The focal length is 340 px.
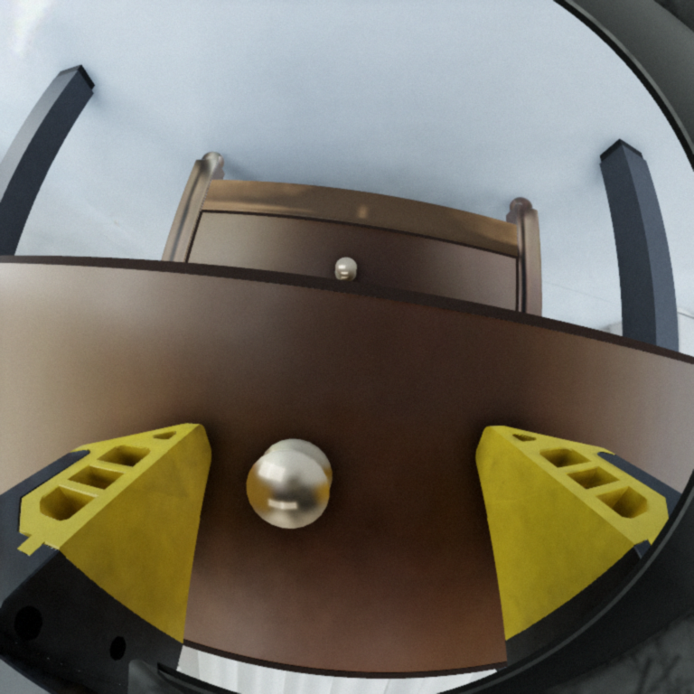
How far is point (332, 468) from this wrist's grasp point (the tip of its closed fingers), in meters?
0.010

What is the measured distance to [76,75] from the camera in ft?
0.630

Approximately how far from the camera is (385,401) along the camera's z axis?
0.332 ft

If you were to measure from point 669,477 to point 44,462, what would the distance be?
276 millimetres

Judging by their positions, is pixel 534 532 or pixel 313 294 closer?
pixel 534 532

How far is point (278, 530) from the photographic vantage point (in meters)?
0.095

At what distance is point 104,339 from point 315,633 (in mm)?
130

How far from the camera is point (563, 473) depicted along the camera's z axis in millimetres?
60

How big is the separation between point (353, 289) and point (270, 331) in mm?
29

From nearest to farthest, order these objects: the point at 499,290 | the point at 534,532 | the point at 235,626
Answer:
the point at 534,532 → the point at 235,626 → the point at 499,290

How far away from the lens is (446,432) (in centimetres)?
10.1

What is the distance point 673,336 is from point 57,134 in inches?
24.53

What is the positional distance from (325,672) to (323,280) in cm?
14.6

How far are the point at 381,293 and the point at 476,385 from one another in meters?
0.042

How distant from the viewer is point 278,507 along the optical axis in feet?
0.252

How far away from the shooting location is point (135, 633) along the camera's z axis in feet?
0.140

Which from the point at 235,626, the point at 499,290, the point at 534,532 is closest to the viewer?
the point at 534,532

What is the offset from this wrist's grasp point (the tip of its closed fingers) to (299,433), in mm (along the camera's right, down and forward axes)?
(-14, -2, 3)

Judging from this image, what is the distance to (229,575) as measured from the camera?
0.092 metres

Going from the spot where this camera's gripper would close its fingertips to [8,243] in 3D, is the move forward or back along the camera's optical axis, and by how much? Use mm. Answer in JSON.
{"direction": "forward", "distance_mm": 97}

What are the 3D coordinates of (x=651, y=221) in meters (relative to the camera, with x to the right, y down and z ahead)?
(0.288, -0.118, 0.212)

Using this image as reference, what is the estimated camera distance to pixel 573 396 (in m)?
0.103

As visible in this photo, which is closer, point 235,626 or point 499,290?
point 235,626

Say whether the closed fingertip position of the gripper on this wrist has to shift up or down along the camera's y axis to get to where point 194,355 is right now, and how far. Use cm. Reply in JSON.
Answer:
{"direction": "up", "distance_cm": 2.6}

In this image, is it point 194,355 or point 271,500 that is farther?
point 194,355

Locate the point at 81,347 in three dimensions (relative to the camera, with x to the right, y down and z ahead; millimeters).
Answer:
(-99, 0, 100)

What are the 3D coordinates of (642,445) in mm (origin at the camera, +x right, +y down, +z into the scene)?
(126, 42, 101)
